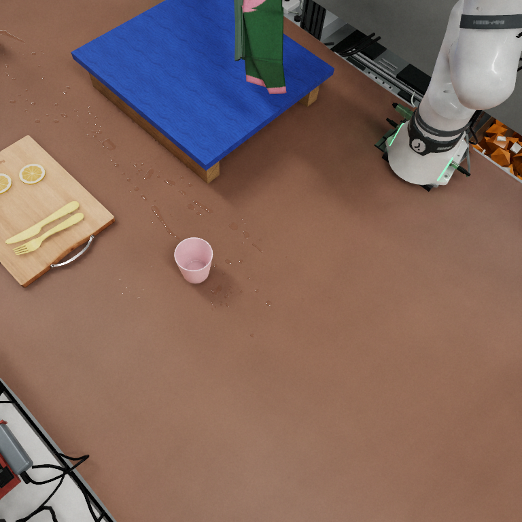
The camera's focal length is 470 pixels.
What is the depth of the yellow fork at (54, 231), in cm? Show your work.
True size ≈ 15.7 cm
Opposite edges: (17, 253), (84, 215)
Apparent size = sqrt((84 - 17)^2 + (253 - 215)^2) = 77 px
Depth = focal length * true size / apparent size = 470 * 15.7 / 77 = 95.8 cm
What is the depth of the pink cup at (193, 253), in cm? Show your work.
True size ≈ 10.1 cm
Opposite edges: (193, 237), (193, 283)
Apparent size = 283 - 237 = 46 px
Depth = focal length * true size / apparent size = 470 * 10.1 / 46 = 103.2 cm
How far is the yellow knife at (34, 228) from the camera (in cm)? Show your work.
True size ≈ 16.5 cm
Opposite edges: (10, 243), (78, 203)
Apparent size = sqrt((78 - 10)^2 + (243 - 203)^2) = 79 px
Depth = focal length * true size / apparent size = 470 * 16.5 / 79 = 98.2 cm
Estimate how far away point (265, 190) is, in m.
1.145
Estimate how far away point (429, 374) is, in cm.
96.4
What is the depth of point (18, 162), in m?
1.114
